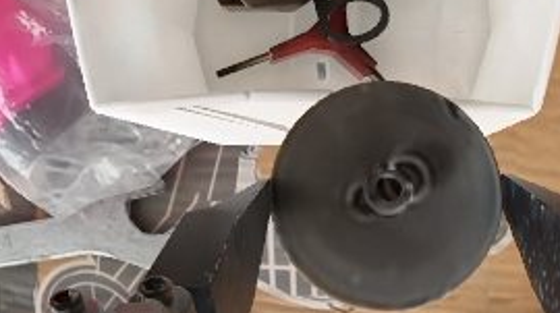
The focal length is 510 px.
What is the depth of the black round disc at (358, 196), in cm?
13.1
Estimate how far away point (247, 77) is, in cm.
27.1
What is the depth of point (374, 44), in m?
0.262
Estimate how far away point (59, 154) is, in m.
0.252
